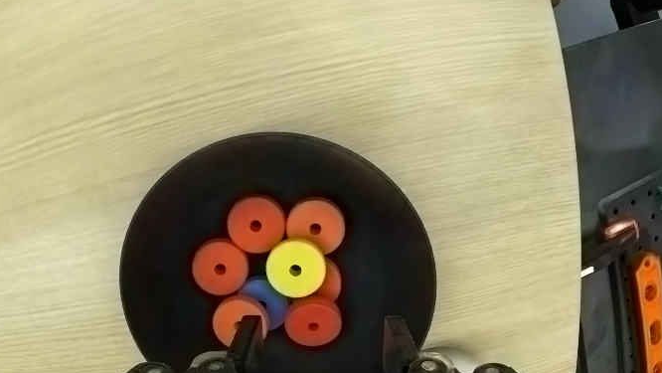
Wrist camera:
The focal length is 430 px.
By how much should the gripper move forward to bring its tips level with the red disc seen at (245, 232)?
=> Something like 3.9in.
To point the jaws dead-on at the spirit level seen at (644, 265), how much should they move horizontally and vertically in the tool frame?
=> Move 12.8in right and 1.4in down.
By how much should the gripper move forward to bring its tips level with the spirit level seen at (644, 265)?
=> Something like 6.7in.
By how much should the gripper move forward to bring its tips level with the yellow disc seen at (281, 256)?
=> Something like 3.5in.
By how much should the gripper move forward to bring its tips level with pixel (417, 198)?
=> Something like 4.6in.
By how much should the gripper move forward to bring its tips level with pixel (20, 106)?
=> Something like 4.4in.
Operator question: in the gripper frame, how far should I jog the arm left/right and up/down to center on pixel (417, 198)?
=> You'd move 2.5in right and 1.4in up.
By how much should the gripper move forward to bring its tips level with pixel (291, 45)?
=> Something like 4.6in.
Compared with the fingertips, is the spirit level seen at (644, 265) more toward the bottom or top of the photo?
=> The spirit level seen at (644, 265) is closer to the top edge than the fingertips.
